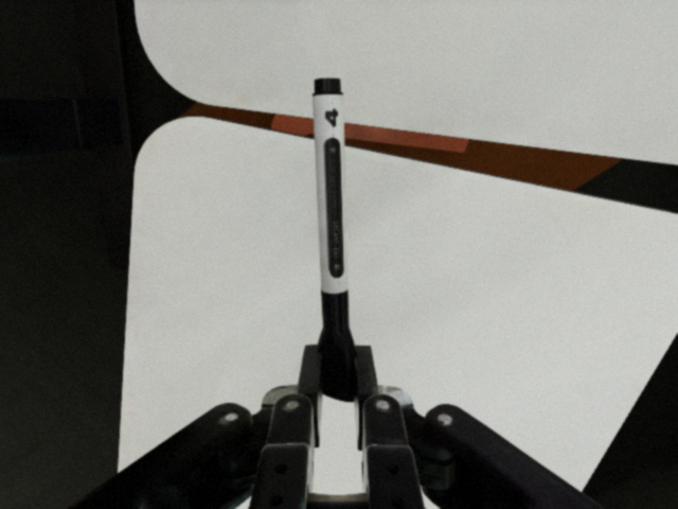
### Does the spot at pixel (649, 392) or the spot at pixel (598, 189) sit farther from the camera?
the spot at pixel (649, 392)

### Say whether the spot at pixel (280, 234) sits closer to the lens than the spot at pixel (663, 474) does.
yes

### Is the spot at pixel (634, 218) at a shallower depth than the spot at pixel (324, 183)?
no

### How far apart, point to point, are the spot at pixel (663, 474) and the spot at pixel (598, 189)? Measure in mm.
878 millimetres

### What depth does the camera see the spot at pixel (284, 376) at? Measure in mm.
282 millimetres

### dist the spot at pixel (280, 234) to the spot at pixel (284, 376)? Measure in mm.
104 millimetres

